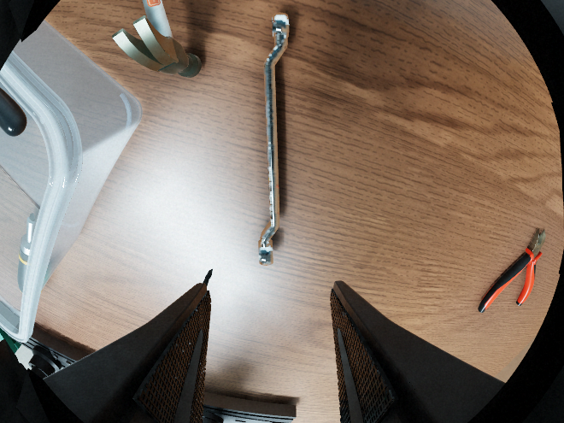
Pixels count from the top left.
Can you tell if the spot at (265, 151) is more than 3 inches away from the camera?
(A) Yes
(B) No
A

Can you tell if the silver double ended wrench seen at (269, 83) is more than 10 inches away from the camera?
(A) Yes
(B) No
B

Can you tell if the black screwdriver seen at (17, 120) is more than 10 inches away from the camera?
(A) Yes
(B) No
B

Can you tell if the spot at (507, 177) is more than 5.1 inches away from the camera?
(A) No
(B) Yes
B

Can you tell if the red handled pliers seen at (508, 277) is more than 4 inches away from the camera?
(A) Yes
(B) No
A

